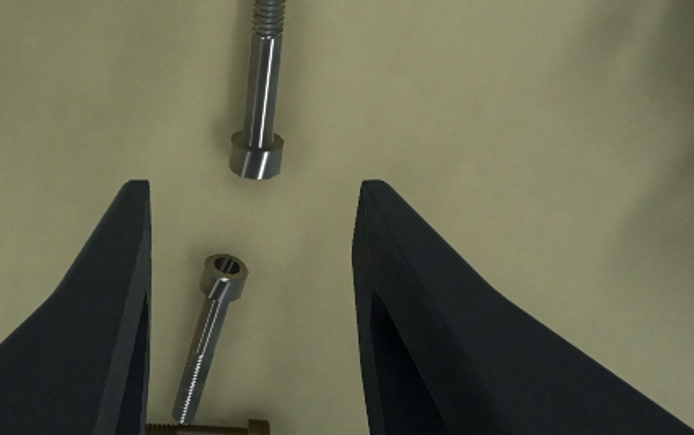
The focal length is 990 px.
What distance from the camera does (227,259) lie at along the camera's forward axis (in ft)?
0.610

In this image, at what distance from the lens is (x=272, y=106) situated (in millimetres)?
165

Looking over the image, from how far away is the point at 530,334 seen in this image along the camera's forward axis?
0.312ft

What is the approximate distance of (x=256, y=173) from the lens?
0.552ft

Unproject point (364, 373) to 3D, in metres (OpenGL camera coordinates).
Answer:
(0.002, -0.020, -0.132)

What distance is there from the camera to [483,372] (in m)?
0.088

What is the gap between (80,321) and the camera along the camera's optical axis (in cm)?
9.1

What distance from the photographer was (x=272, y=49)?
160 mm

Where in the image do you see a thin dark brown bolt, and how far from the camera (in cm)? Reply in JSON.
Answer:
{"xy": [199, 434], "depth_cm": 20.5}

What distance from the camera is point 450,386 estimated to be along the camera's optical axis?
0.096 m
